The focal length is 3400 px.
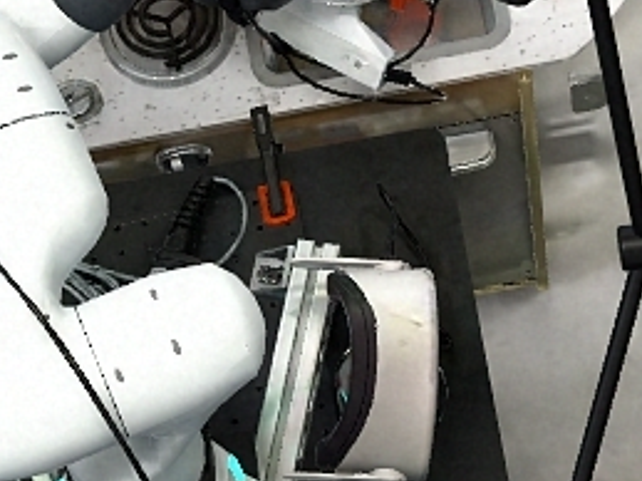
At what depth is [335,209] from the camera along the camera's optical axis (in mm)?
3045

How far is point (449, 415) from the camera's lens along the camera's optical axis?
116.58 inches

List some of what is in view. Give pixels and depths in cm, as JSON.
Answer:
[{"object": "headset", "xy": [387, 388], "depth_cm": 281.6}]

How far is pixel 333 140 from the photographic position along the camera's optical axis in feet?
10.892

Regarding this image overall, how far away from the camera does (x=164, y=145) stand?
327.2 cm

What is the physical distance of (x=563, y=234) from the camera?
3.772 metres

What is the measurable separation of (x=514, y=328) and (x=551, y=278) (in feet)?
0.233

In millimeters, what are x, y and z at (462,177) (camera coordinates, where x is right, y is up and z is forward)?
(143, 64, 3451)

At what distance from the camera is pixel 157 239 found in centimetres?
303.7

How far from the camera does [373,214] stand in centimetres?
304.0

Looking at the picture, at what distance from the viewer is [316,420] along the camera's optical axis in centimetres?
295.8

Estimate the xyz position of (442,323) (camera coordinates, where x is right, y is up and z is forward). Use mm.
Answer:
(107, -73, 2994)
